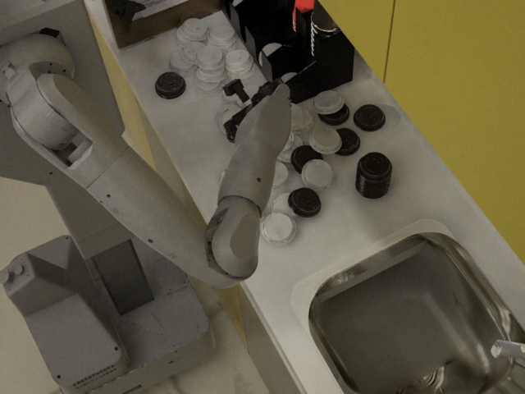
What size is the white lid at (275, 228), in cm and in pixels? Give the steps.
True size ≈ 8.5 cm
Edges: (261, 228), (296, 228)
Size in pixels = 296 - 261 = 35 px
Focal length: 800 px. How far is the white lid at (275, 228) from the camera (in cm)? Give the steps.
Distance from the camera = focal length · true size / size in pixels = 800 · 8.5 / 35 = 194.3 cm
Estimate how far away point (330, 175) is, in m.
2.002
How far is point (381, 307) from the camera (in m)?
2.026
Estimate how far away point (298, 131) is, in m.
2.095
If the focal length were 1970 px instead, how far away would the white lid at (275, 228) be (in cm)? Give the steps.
Distance from the camera = focal length · true size / size in pixels = 1970 · 8.5 / 35 = 478.4 cm
